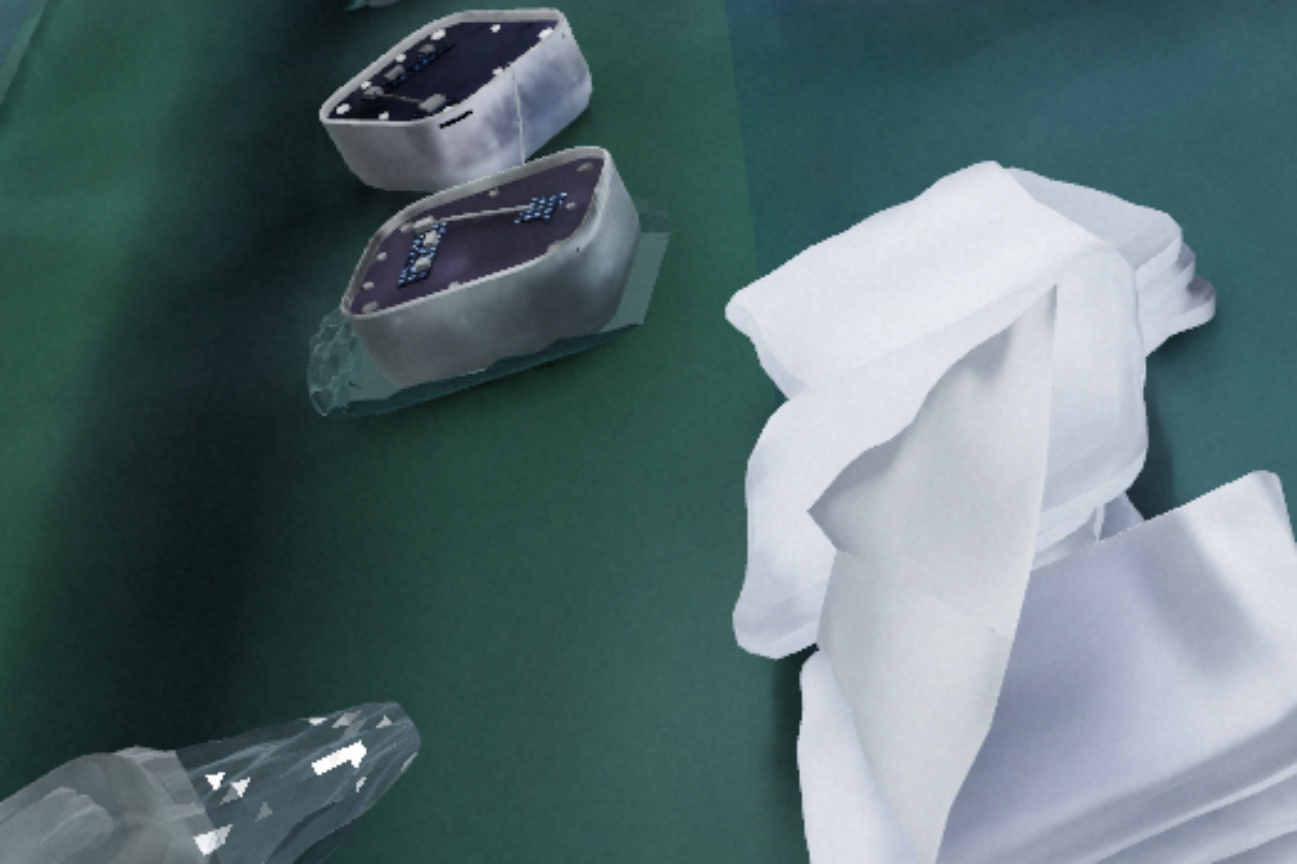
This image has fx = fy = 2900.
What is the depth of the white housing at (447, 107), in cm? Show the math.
Real size ≈ 11.3 cm
Edge pixels: (344, 159), (576, 43)
Size in pixels = √((576 - 344)² + (159 - 43)²) = 259 px
Distance from the camera = focal length · real size / size in pixels = 2900 · 11.3 / 259 = 126.5 cm
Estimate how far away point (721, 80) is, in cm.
121.2
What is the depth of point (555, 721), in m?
0.849
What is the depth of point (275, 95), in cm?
141.9
